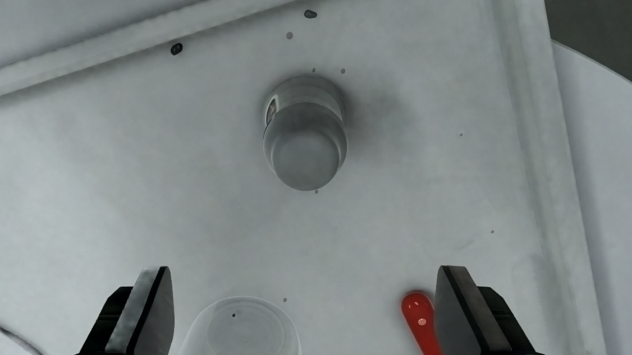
Query: how far do I still have to push forward to be even with the grey shaker
I need it in centimeters.
Result: 10.1
Query: With 22 centimeters more along my pointing direction, would I still be short of the spot at (373, 296)? Reply YES or NO.
Result: NO.
Query: How much do the fingers need to go left or right to get in line with the grey shaker in centimeters? Positive means right.
Result: -0.5
Query: In the robot's wrist image, does the tool tip move up or down to aim at the grey shaker?
Result: up
Query: Lining up with the spot at (373, 296) — what's the left/right and up/down move for the gripper in centimeters? Positive means right and down.
Result: (4.2, 10.6)
